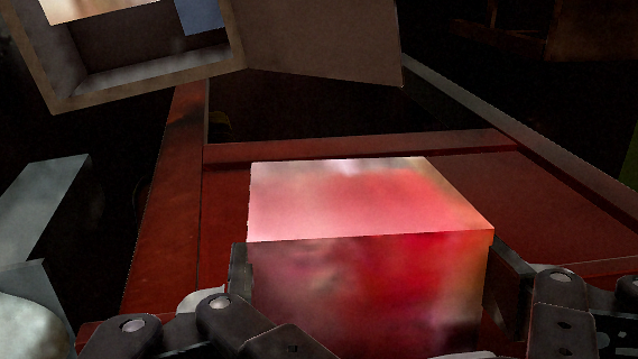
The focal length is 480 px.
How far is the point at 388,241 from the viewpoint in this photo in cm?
14.1

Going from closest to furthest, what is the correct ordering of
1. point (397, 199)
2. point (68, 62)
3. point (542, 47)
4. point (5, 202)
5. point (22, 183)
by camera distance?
point (397, 199) < point (68, 62) < point (542, 47) < point (5, 202) < point (22, 183)

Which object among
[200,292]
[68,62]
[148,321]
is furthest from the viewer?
[68,62]

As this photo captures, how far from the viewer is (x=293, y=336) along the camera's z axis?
0.093 metres

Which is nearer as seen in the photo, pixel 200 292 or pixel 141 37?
pixel 200 292

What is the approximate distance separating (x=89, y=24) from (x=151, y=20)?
74 mm

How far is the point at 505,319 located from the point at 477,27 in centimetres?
86.3

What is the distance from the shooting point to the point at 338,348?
15.4cm

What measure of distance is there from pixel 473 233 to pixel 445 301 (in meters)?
0.025

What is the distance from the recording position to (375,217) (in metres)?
0.151

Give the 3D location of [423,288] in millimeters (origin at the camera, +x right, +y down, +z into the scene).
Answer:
(33, 34, 149)

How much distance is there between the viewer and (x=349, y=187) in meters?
0.174

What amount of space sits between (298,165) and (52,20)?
16.99 inches

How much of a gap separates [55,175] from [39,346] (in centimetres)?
41.7

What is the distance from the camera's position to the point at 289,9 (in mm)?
411

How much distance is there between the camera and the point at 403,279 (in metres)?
0.147

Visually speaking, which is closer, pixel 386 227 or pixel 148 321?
pixel 148 321

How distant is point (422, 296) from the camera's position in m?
0.150

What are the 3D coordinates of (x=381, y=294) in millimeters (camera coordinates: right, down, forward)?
(20, 36, 148)

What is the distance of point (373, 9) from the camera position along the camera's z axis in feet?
1.135

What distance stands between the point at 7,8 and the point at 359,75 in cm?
32.5

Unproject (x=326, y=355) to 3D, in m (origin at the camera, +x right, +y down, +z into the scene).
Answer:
(0.001, 0.032, 0.087)

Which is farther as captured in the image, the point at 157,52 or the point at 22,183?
the point at 22,183
